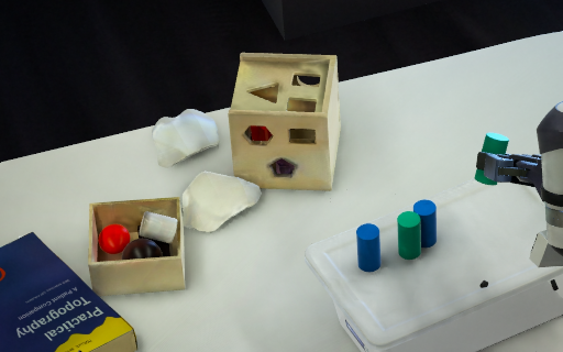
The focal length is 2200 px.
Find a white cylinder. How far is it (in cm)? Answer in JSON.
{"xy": [152, 221], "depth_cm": 295.8}
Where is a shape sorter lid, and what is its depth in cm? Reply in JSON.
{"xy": [269, 73], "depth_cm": 309.4}
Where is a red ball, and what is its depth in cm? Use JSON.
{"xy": [110, 233], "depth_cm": 301.2}
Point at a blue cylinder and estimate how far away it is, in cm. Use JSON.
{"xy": [370, 248], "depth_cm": 277.2}
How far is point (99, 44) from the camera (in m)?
4.580
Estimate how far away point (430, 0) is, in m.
4.614
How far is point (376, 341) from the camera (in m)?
2.714
